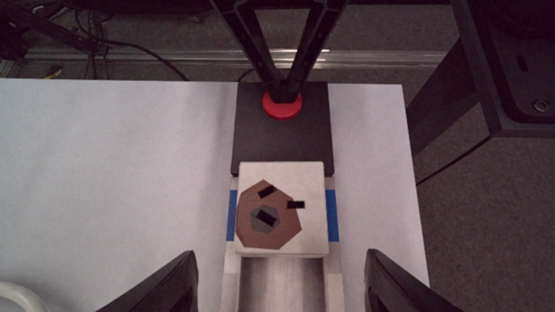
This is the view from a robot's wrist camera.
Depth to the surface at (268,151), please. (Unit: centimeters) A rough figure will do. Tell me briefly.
It's 16 centimetres away.
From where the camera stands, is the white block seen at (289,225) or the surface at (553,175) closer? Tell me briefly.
The white block seen at (289,225) is closest.
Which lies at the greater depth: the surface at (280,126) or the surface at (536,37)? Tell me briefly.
I'd go with the surface at (536,37).
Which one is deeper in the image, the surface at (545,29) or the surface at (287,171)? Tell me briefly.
Probably the surface at (545,29).
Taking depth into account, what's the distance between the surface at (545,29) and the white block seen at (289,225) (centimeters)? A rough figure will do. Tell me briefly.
Looks like 24 centimetres.
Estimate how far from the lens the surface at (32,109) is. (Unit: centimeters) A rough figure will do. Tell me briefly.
Maybe 22 centimetres.
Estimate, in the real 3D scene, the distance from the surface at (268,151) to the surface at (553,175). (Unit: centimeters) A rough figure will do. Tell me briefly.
Straight line: 106 centimetres.
